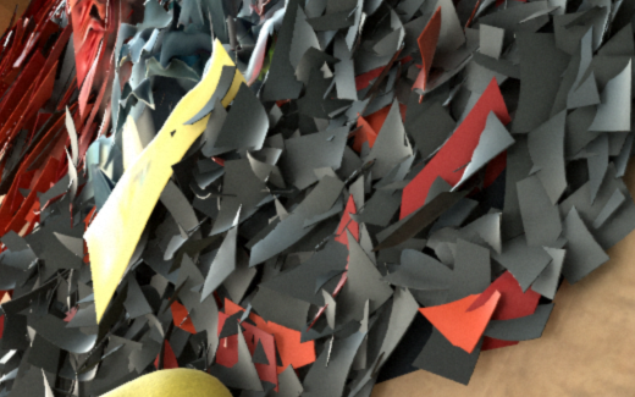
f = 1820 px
> How far into the scene is the spot at pixel (237, 39), counting from the camera, in m? Leave out the unit.
2.26
> How far do you reckon the spot at pixel (84, 77) is from the spot at pixel (572, 293), in m? Leave out the unit.
1.07
> Let me check the distance from the spot at pixel (465, 126) to the spot at pixel (4, 386). Report lengths in m. Leave out the unit.
0.87
> The spot at pixel (572, 293) is how far from the camera, in m? Leave out the unit.
1.66
